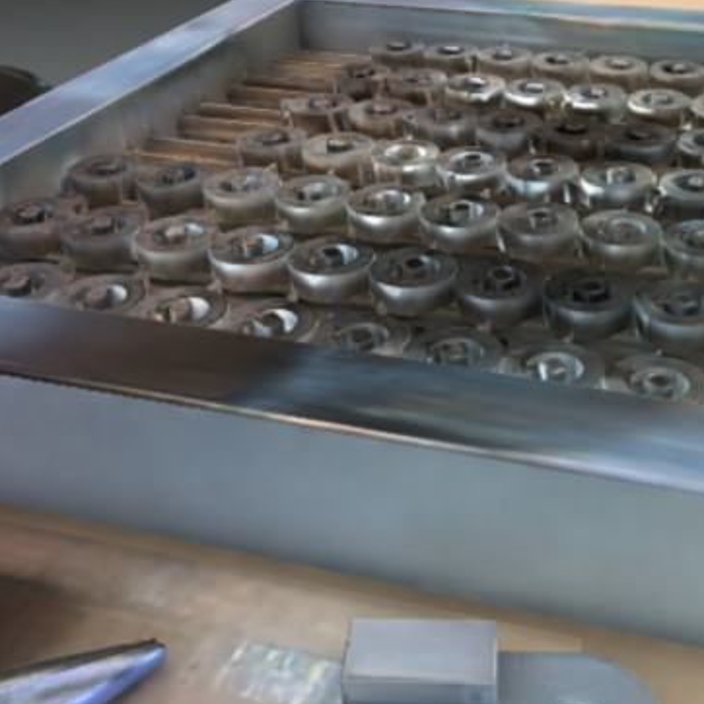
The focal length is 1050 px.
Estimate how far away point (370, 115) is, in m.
0.346
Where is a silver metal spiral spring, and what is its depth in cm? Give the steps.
Location: (537, 226)
Edge pixels: (498, 228), (577, 228)
Size in pixels = 577 - 498 = 79 px
Real size ≈ 2.1 cm
Depth = focal length * real size / size in pixels = 1050 * 2.1 / 79 = 27.9 cm
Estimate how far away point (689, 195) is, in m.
0.291
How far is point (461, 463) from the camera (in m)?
0.180
